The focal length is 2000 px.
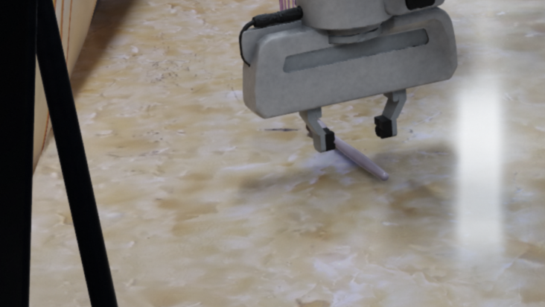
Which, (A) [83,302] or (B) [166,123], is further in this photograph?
(B) [166,123]

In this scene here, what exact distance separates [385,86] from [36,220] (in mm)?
338

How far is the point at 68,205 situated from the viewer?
177.2 centimetres

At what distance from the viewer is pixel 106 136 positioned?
1.940m

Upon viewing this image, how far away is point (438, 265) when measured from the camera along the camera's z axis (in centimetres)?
159.4

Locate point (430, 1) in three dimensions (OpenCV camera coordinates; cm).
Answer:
(14.1, -13.5, 178.4)

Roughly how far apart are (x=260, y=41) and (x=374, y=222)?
19.8 cm

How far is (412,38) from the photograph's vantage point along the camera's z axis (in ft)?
5.932

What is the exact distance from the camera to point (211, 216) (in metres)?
1.724

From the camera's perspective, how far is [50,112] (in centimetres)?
102.8

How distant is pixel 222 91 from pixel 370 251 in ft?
1.523

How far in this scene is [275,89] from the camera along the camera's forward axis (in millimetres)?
1767

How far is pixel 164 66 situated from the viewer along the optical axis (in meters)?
2.144

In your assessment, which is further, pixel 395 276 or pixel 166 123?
pixel 166 123

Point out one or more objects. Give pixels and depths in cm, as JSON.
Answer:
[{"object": "thin makeup brush", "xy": [345, 149], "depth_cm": 183.8}]

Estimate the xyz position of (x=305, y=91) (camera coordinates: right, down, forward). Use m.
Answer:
(0.030, -0.055, 1.779)

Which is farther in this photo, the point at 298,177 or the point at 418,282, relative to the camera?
the point at 298,177

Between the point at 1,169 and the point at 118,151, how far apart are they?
3.643ft
